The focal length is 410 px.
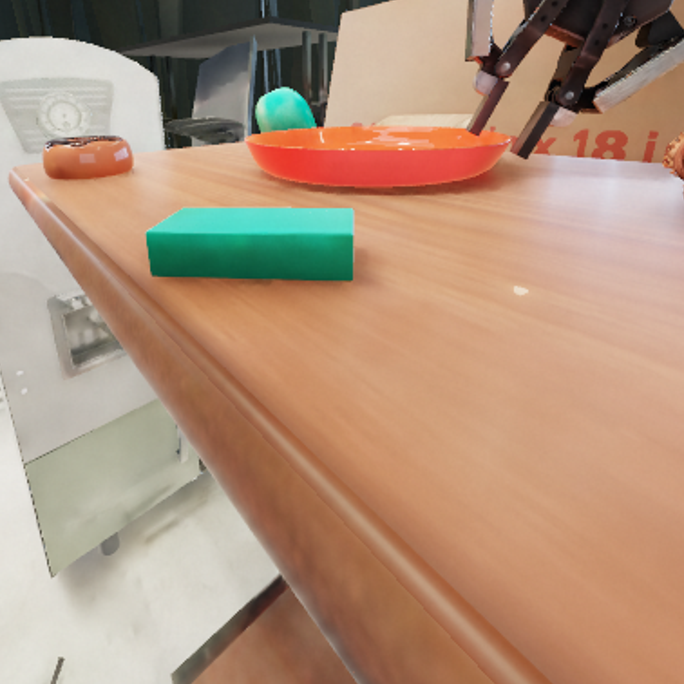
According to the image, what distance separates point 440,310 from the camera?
0.345ft

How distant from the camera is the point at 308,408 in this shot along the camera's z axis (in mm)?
77

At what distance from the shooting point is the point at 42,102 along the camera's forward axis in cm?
40.3

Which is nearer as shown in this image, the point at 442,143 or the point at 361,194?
the point at 361,194

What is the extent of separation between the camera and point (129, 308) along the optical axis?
110 millimetres

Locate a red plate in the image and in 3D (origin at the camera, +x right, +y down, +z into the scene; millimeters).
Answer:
(306, 151), at (-19, -105, 199)

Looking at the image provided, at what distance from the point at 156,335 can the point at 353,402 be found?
0.051 meters

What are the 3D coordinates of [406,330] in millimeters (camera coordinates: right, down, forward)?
(14, -6, 97)

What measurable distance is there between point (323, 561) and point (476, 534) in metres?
0.019

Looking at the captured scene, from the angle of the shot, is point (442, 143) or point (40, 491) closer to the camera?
point (442, 143)

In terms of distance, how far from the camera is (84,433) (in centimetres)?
67.2

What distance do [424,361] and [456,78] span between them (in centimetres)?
40.6

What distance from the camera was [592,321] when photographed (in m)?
0.102

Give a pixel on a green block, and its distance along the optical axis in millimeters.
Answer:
(225, 234), 110 millimeters

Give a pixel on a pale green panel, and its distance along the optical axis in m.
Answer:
(78, 500), 0.723 m

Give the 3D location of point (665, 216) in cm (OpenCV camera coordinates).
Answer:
(13.1, -5.6, 17.2)

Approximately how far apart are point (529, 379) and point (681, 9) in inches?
14.42

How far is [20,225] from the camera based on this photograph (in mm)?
463

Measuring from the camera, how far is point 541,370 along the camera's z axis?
0.286ft

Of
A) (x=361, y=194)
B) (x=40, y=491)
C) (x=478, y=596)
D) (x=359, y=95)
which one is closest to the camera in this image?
(x=478, y=596)
